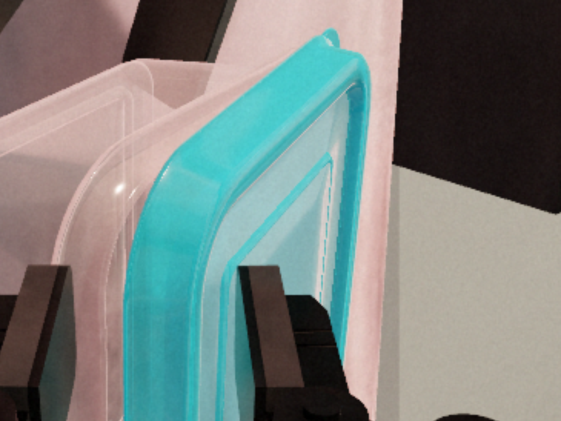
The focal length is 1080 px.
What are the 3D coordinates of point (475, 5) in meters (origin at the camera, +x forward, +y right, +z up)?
(0.542, 0.095, 0.100)

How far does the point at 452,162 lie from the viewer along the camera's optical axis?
22.54 inches

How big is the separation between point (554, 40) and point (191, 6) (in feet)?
0.969

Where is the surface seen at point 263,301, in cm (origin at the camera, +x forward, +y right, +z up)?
(16.4, -0.3, -1.4)

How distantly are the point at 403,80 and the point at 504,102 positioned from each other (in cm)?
6.5

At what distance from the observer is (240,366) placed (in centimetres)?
17.1

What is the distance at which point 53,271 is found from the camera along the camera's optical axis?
0.558 feet

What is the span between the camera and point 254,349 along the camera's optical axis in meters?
0.152

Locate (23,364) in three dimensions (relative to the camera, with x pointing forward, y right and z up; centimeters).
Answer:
(14.6, -3.5, -2.1)

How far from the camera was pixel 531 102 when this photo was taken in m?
0.530

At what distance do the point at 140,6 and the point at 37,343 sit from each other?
135 mm

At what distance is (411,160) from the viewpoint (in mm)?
593

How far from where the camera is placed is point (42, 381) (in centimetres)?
14.5

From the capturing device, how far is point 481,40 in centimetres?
54.4

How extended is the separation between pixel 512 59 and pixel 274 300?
0.394 meters

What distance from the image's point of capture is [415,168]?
0.592 meters
